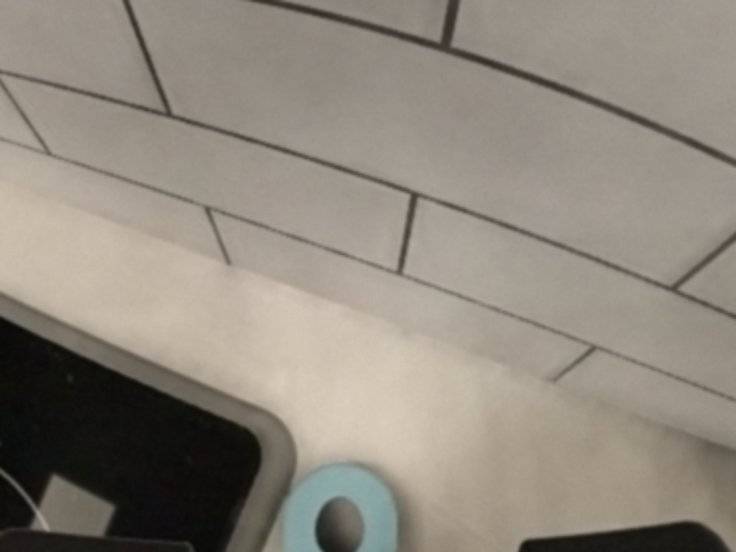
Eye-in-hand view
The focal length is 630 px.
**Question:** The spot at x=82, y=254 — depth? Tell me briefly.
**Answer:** Somewhere near 18.2 centimetres.

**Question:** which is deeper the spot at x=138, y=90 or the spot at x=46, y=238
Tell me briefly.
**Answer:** the spot at x=46, y=238

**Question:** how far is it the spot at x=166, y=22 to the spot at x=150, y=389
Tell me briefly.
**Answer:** Just about 10.7 centimetres.

